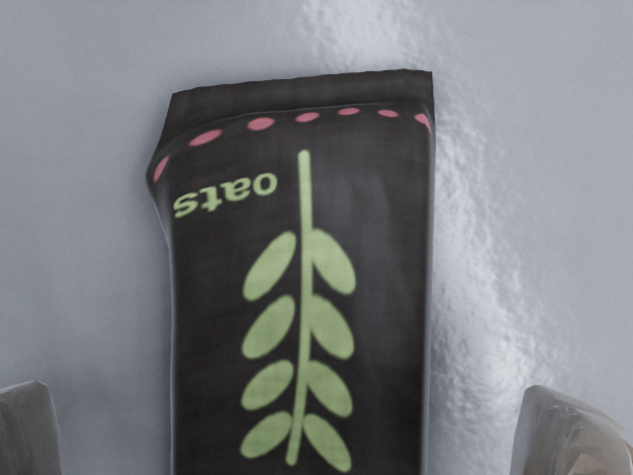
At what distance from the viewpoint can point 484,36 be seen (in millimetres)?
124

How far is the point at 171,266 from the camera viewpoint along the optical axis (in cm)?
12.0

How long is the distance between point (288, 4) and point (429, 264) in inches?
2.54

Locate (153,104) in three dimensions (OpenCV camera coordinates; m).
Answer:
(-0.036, -0.030, 0.128)

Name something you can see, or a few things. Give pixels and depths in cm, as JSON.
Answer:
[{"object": "small snack packet", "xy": [278, 187], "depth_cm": 11.1}]

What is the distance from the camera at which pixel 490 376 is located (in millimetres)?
134

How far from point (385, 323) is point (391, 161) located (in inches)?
1.28

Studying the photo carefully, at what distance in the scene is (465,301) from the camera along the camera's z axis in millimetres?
131

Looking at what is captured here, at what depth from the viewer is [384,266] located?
0.11 m

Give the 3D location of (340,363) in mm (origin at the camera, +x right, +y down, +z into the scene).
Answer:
(5, 26, 116)

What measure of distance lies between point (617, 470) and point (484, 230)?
0.07 meters

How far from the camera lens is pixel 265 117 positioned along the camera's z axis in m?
0.12

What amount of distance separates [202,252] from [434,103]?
0.06 meters

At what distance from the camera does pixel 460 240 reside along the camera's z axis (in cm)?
13.0

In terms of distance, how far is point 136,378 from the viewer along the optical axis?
136 mm

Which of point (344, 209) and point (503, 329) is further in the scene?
point (503, 329)
